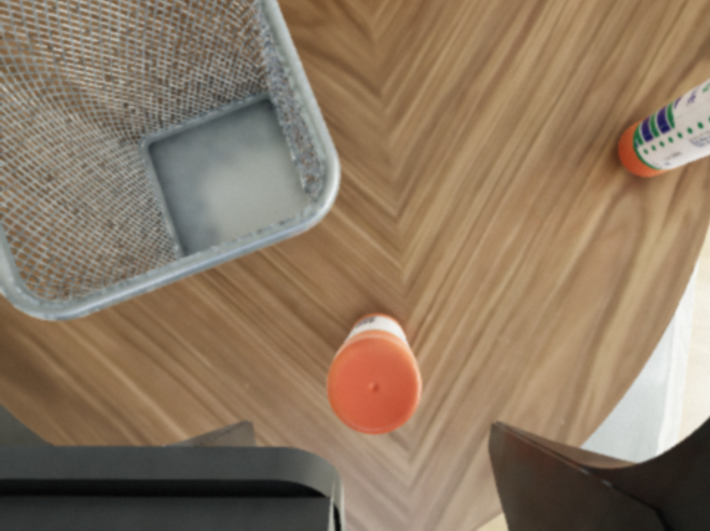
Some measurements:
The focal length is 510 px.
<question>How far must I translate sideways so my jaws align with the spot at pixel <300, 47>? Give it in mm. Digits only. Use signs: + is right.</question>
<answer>-38</answer>
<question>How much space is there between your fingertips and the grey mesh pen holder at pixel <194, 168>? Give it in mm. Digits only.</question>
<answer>159</answer>
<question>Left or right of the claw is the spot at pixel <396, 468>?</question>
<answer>right</answer>
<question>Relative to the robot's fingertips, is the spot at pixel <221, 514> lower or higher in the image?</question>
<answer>Lower</answer>
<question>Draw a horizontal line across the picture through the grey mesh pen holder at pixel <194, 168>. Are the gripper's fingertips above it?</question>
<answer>No</answer>
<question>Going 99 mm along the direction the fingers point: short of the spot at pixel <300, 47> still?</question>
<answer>Yes</answer>
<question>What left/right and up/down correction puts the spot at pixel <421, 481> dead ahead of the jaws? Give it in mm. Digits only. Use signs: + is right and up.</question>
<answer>[+22, -89]</answer>
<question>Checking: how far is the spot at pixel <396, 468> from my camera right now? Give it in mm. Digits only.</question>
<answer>242</answer>
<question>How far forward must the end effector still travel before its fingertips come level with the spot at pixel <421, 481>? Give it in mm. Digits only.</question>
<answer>45</answer>
